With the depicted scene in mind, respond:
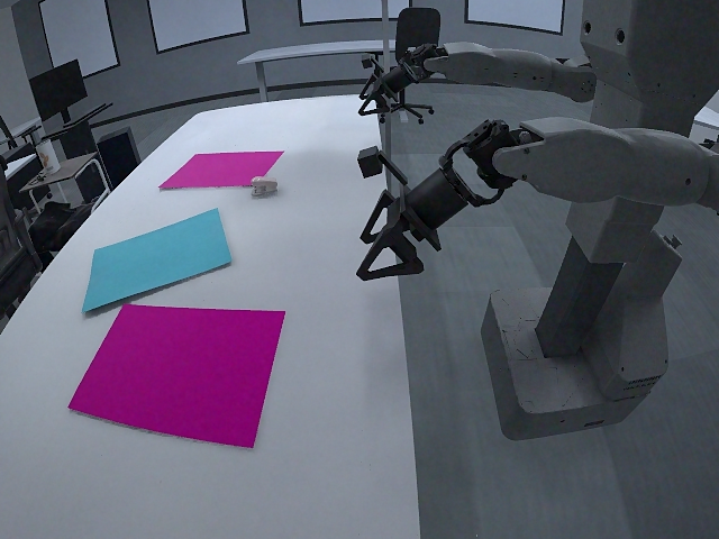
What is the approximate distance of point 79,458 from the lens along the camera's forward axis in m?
0.34

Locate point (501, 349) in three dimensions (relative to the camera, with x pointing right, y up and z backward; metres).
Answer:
(0.447, -0.253, -1.084)

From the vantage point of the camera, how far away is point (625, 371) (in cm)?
81.0

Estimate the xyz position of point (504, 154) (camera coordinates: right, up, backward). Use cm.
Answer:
(15.4, 12.2, -35.7)

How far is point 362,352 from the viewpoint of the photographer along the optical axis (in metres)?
0.47

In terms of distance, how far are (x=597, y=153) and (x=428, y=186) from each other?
20.5 centimetres

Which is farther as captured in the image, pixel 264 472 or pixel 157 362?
pixel 157 362

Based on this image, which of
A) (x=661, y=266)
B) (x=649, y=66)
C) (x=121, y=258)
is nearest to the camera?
(x=649, y=66)

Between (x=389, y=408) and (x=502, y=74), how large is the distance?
80.0cm

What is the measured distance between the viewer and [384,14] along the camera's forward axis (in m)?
1.25

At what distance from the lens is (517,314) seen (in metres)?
1.15

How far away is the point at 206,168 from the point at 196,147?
22.7cm

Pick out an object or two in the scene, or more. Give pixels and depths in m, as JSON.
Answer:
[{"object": "magenta paper sheet", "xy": [154, 391], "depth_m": 0.422}, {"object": "small pale pink fastener", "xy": [266, 188], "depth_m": 0.794}, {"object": "light blue paper sheet", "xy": [183, 244], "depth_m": 0.674}]

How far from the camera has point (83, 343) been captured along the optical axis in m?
0.49

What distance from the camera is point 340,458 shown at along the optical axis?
0.36 metres

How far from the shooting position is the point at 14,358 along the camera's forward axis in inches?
17.77

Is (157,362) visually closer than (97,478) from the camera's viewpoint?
No

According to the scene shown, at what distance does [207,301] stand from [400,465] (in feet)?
1.25
